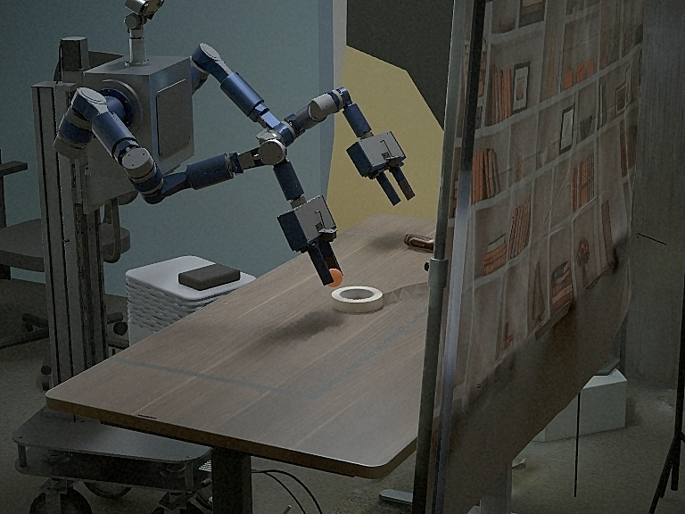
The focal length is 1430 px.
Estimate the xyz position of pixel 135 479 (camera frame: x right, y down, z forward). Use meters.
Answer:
(-0.545, 0.585, 3.767)

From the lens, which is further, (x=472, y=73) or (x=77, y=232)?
(x=77, y=232)

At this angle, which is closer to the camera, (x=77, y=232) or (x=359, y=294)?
(x=359, y=294)

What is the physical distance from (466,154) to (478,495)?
2.801 feet

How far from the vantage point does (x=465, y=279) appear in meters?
2.599

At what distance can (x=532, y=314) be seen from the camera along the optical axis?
10.096ft

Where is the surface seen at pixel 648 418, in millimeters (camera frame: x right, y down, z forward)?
(1026, 542, 4800)

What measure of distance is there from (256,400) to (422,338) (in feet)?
1.549

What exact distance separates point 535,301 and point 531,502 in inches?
51.24

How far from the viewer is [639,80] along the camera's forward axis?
3.794 m

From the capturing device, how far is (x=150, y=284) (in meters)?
4.316

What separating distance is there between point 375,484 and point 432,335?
6.492 feet

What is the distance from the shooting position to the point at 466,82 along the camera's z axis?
8.042ft

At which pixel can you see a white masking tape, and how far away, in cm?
(350, 305), 323.4 cm

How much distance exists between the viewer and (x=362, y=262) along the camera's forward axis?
3.598m

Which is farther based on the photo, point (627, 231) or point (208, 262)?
point (208, 262)

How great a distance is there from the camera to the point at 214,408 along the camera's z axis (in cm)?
272.4

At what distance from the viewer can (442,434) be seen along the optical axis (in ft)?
8.150
